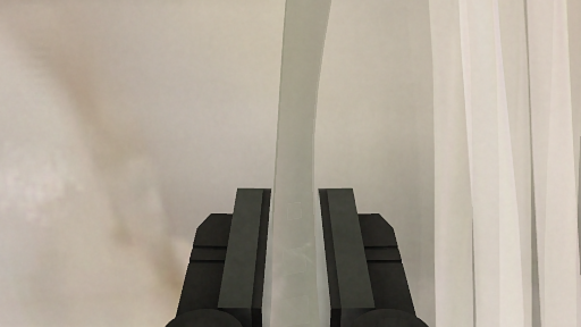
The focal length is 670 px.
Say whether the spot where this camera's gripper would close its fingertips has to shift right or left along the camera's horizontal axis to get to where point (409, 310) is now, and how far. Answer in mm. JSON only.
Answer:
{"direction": "right", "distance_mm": 18}

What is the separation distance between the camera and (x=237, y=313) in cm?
10.0

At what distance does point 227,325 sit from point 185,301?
14 millimetres

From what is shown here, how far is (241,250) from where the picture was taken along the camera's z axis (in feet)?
0.366

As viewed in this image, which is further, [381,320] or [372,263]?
[372,263]

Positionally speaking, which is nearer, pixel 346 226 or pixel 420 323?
pixel 420 323

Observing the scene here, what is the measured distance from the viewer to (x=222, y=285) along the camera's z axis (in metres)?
0.104

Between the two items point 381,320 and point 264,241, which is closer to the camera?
point 381,320

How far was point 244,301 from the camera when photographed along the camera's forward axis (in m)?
0.101

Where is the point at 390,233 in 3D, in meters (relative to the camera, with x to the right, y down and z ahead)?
(0.018, 0.013, 0.123)

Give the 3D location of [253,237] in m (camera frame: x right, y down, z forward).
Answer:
(-0.006, 0.013, 0.115)

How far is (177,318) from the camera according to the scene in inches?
3.78

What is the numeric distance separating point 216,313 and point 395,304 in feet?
0.095

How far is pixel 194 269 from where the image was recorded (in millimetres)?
114

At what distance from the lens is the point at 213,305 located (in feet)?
0.346

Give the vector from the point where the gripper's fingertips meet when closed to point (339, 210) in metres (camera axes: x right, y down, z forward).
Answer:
(0.008, -0.008, -0.009)

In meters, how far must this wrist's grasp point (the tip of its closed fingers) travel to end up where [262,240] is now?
0.018

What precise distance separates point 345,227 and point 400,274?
12 millimetres

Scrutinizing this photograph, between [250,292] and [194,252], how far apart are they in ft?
0.063

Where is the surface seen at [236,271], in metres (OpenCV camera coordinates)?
(-0.009, 0.017, 0.107)

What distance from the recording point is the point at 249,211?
0.122 meters

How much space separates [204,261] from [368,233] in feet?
0.099

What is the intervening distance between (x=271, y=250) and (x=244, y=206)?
14 mm

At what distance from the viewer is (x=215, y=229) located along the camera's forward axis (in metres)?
0.124
